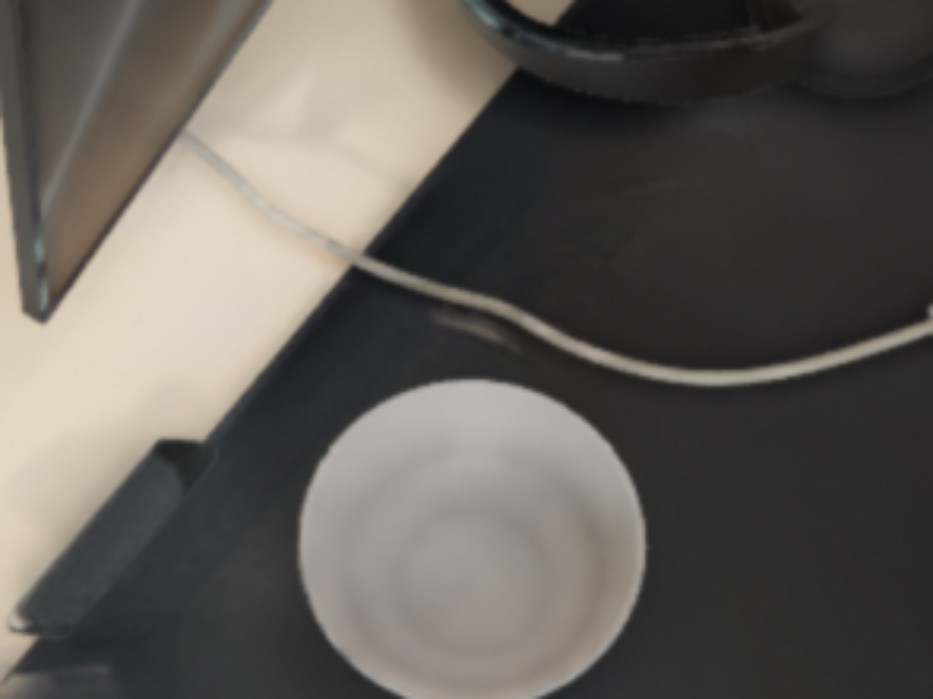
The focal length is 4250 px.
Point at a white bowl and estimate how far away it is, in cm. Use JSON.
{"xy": [466, 532], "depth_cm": 157.9}
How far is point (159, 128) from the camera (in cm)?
158.1
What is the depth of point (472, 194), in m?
1.652
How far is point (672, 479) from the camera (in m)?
1.595
